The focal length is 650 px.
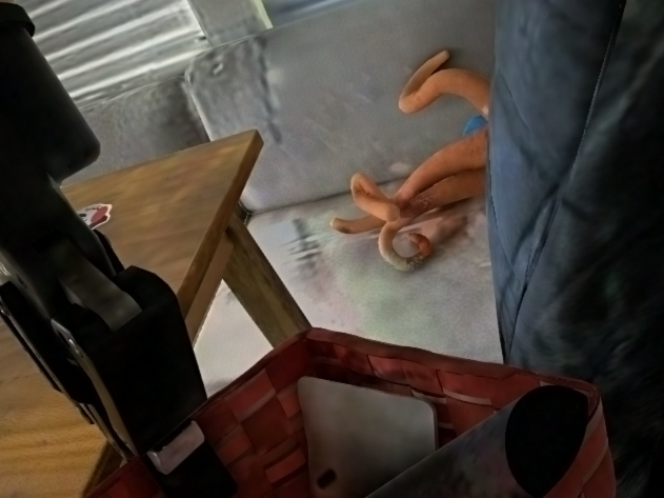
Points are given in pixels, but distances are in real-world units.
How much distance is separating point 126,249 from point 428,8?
37.07 inches

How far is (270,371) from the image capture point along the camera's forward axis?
252 millimetres

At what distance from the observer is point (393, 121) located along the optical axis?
1381 mm

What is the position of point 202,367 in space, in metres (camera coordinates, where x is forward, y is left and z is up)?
(1.296, 0.259, -0.237)

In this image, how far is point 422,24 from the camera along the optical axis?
49.82 inches

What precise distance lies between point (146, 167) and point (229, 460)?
0.448 meters

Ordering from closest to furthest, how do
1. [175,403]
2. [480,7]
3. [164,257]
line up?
1. [175,403]
2. [164,257]
3. [480,7]

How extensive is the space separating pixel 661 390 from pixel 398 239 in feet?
3.232

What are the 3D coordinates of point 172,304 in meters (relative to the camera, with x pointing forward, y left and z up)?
(0.170, 0.042, -0.015)

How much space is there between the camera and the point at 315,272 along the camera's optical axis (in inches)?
53.40

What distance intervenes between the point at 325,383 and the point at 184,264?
0.242 meters

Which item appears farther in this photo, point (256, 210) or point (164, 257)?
point (256, 210)

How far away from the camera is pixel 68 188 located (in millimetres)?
673

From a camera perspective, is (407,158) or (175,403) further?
(407,158)

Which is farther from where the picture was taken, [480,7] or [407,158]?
[407,158]

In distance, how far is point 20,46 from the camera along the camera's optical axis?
0.186 meters

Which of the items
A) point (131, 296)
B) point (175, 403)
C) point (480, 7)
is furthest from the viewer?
point (480, 7)

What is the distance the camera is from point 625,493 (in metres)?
0.388

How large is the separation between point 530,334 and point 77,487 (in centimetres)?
24.2

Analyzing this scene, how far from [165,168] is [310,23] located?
854 millimetres

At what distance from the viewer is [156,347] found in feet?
0.571

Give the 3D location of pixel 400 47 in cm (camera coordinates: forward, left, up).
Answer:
(129.7, -13.8, 40.6)

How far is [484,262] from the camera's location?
1.181 m
